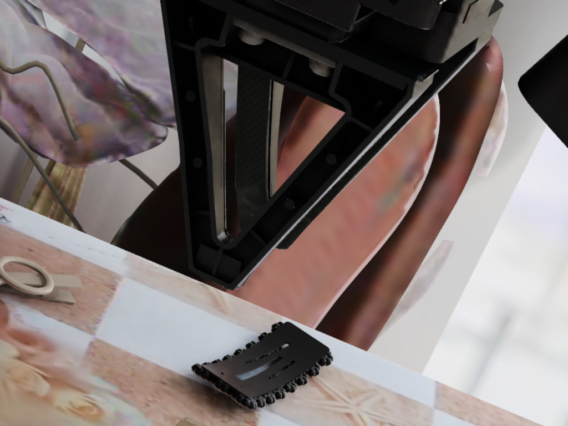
Work out how far the black scalloped snap clip at (249,393) is from the camera's viewpoint. Answer: 78.9cm.
Estimate the distance from the camera to the beige hair clip at (51,287). Answer: 80.0cm.
Between the point at (336,169) and the point at (472,113), which is nearer the lens? Answer: The point at (336,169).
Compute the depth of the point at (126,75) in camera coordinates. Answer: 122.0cm.
Checking: how far is the point at (431,133) from my camera right now? Answer: 114.8cm.
how far is it the point at (126,75) to the black scalloped snap clip at (249,393) Answer: 45.9cm.
